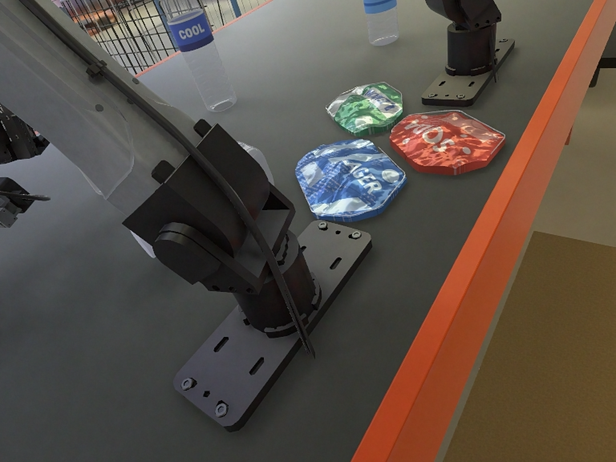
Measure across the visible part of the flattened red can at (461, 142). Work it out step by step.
True span ≈ 12.5 cm
Edges: (389, 142), (505, 142)
Apparent span = 505 - 389 = 116 px
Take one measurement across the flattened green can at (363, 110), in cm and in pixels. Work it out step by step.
True span ≈ 10.4 cm
Edges: (330, 117), (402, 102)
Apparent span = sqrt((402 - 330)^2 + (117 - 102)^2) = 74 px
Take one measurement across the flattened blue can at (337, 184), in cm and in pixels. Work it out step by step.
True span ≈ 10.9 cm
Edges: (306, 199), (392, 160)
Apparent span = sqrt((392 - 306)^2 + (199 - 160)^2) = 94 px
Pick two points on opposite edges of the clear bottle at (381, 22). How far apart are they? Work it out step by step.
True span ≈ 5.6 cm
Edges: (367, 23), (397, 21)
Apparent span = sqrt((397 - 367)^2 + (23 - 21)^2) = 30 px
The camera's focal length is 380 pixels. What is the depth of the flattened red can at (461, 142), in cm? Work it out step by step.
Distance = focal length * true span / apparent span = 380 * 12.5 / 116 = 40.9 cm
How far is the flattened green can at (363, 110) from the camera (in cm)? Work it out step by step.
Distance = focal length * true span / apparent span = 380 * 10.4 / 74 = 53.4 cm
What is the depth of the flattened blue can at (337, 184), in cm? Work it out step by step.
Distance = focal length * true span / apparent span = 380 * 10.9 / 94 = 44.1 cm
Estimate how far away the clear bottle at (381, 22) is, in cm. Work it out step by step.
Distance = focal length * true span / apparent span = 380 * 5.6 / 30 = 70.9 cm
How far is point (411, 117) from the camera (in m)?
0.50
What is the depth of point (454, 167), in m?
0.40
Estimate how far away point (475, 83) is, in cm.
51.9
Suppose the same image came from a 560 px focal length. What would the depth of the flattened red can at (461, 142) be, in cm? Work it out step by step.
Distance = focal length * true span / apparent span = 560 * 12.5 / 116 = 60.3 cm
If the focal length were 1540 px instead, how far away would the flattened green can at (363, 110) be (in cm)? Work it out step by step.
Distance = focal length * true span / apparent span = 1540 * 10.4 / 74 = 216.4 cm
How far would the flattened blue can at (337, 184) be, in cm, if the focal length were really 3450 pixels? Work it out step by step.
Distance = focal length * true span / apparent span = 3450 * 10.9 / 94 = 400.1 cm
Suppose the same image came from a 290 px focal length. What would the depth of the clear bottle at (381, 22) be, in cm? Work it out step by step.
Distance = focal length * true span / apparent span = 290 * 5.6 / 30 = 54.1 cm
